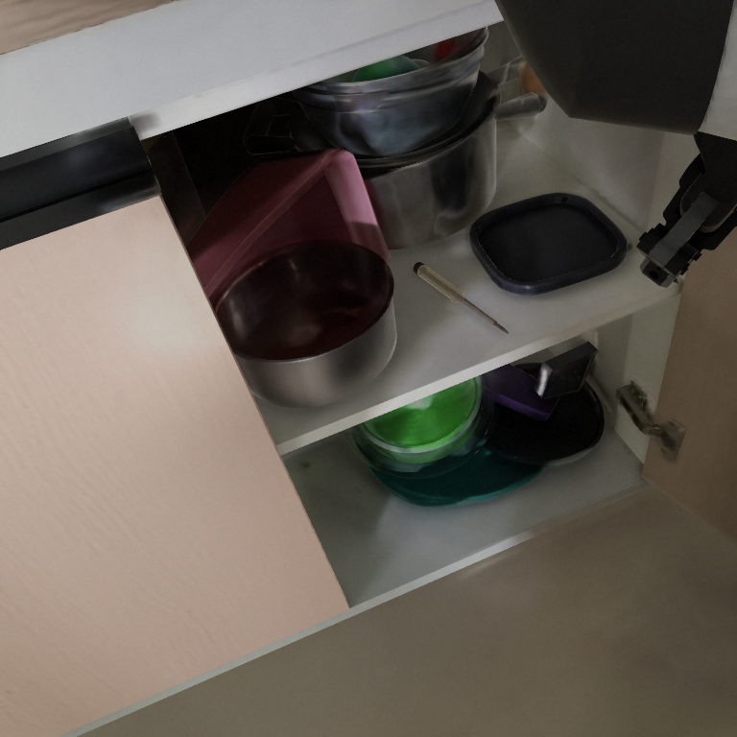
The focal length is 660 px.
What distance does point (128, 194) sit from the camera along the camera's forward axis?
1.162 ft

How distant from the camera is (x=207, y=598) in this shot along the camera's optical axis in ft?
2.104

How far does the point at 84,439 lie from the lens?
0.456 metres

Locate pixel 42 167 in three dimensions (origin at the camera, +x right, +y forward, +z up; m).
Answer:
(-0.169, 0.343, 0.104)

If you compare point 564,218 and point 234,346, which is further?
point 564,218

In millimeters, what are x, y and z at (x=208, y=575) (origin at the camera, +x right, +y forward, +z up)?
(-149, 616, -193)

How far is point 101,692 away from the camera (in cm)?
68.9

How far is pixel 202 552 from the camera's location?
589mm

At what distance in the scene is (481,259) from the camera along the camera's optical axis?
2.149ft

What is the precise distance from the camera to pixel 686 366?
642 millimetres

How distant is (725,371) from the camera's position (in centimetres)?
60.4

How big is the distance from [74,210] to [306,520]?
36.0cm

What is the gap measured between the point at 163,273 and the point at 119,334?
5.1 centimetres

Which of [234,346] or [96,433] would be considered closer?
[96,433]

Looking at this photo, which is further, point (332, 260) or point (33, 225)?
point (332, 260)

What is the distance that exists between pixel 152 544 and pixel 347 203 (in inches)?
13.58

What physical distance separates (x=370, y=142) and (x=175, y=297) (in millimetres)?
324
